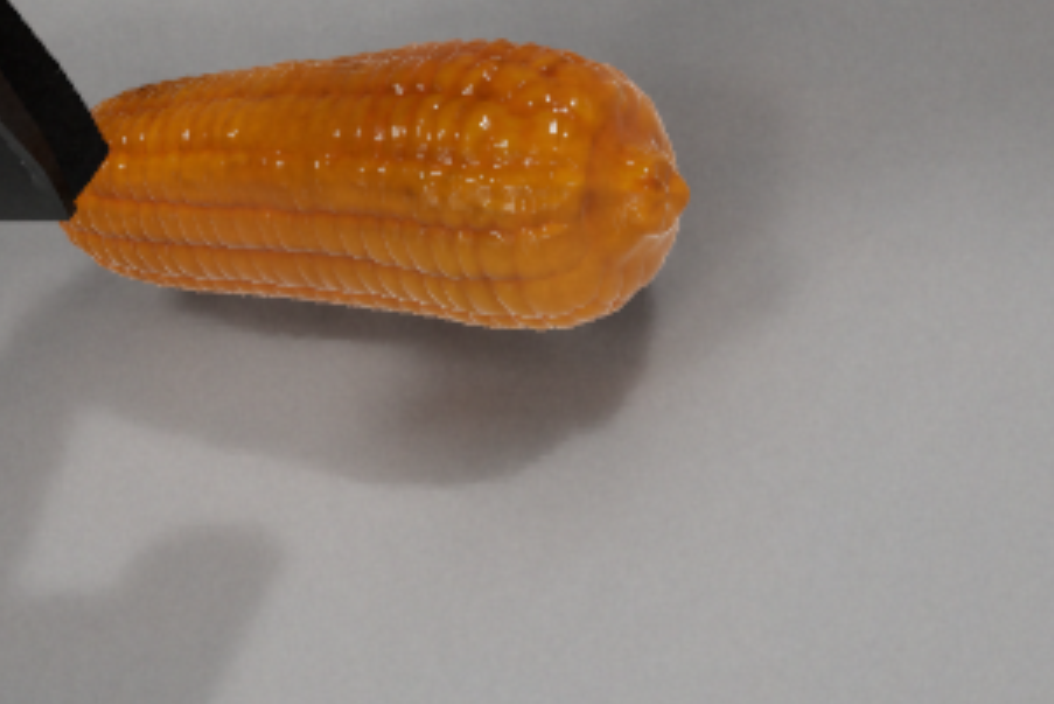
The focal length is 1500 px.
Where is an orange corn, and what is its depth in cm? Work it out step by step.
Location: (509, 232)
Edges: (362, 307), (394, 49)
Span in the image = sqrt((394 - 362)^2 + (307 - 49)^2) = 260 px
Real span: about 4.2 cm
Distance = focal length * real span / span in the image = 1500 * 4.2 / 260 = 24.2 cm
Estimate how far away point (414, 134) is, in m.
0.222
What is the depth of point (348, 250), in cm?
23.8
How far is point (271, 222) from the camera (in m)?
0.243
